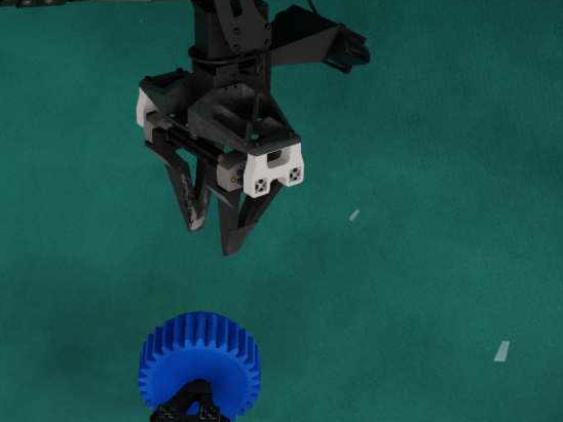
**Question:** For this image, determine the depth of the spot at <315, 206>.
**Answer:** about 1155 mm

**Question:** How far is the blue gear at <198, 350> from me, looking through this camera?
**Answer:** about 964 mm

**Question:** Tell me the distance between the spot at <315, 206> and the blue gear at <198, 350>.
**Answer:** about 241 mm

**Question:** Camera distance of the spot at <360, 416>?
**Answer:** about 1134 mm

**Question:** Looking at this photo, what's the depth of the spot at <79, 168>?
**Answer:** about 1147 mm

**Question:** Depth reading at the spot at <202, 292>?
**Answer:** about 1140 mm

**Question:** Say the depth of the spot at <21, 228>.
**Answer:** about 1137 mm

